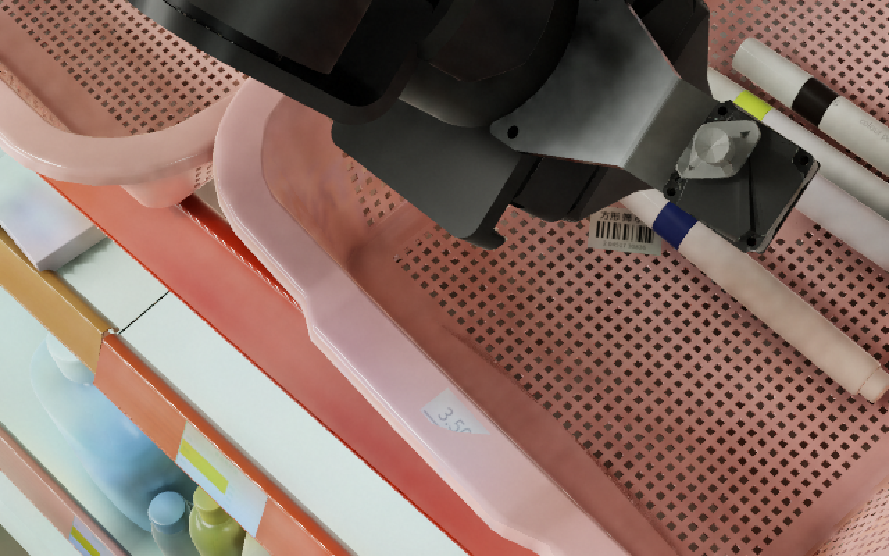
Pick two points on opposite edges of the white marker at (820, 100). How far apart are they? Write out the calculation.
True size ≈ 1.5 cm
Edges: (807, 120), (830, 87)
Size in pixels = √((830 - 807)² + (120 - 87)²) = 40 px
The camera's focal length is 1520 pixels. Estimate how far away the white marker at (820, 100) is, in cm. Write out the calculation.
Depth = focal length · true size / size in pixels = 1520 · 1.5 / 40 = 57.0 cm
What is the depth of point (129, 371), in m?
0.987
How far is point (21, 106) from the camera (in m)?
0.511
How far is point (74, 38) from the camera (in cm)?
63.8
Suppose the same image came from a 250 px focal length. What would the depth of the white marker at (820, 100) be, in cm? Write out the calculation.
Depth = focal length · true size / size in pixels = 250 · 1.5 / 40 = 9.4 cm
